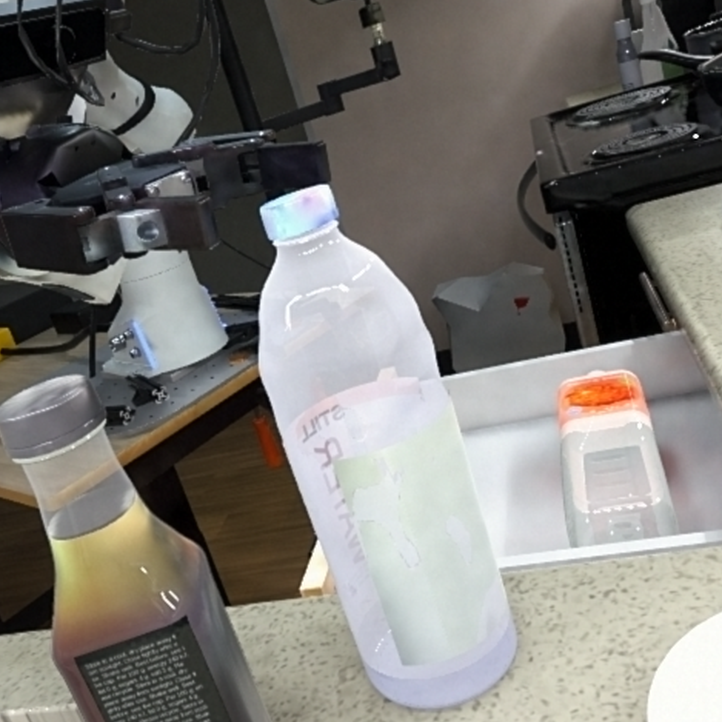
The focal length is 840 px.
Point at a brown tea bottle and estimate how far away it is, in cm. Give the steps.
Location: (150, 673)
Opposite edges: (57, 669), (221, 598)
Apparent size = sqrt((221 - 57)^2 + (669 - 598)^2) = 179 px
Physical size: about 7.5 cm
Distance = focal length * physical size / apparent size = 840 * 7.5 / 179 = 35.2 cm
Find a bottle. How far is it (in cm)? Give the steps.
Location: (602, 484)
Opposite edges: (560, 463), (658, 451)
Apparent size = sqrt((658 - 560)^2 + (463 - 451)^2) = 99 px
Physical size: about 7.5 cm
Distance = focal length * physical size / apparent size = 840 * 7.5 / 99 = 63.6 cm
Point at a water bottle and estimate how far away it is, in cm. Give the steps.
Location: (417, 573)
Opposite edges: (304, 232), (461, 703)
Apparent size = sqrt((461 - 304)^2 + (703 - 232)^2) = 496 px
Physical size: about 23.5 cm
Distance = focal length * physical size / apparent size = 840 * 23.5 / 496 = 39.8 cm
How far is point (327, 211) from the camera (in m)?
0.358
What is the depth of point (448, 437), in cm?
37.8
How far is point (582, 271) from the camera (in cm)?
121.0
